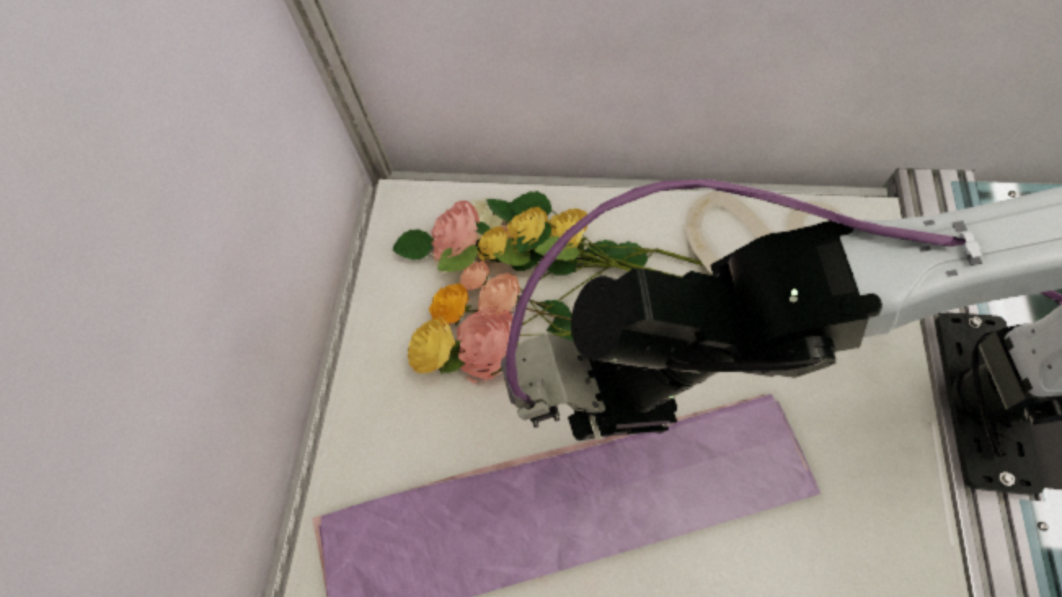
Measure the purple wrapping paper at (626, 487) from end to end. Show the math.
Real size ≈ 55.0 cm
Edge pixels: (323, 577), (795, 438)
Size in the image = √((795 - 323)² + (577 - 438)²) = 492 px
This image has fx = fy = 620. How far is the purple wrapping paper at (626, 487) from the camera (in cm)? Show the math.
Distance from the camera = focal length × real size / size in the image = 620 × 55.0 / 492 = 69.3 cm
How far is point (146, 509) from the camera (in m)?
0.516
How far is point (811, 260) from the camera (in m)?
0.381
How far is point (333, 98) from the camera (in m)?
0.814
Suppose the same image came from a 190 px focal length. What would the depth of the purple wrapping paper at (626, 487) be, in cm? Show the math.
Distance from the camera = focal length × real size / size in the image = 190 × 55.0 / 492 = 21.2 cm
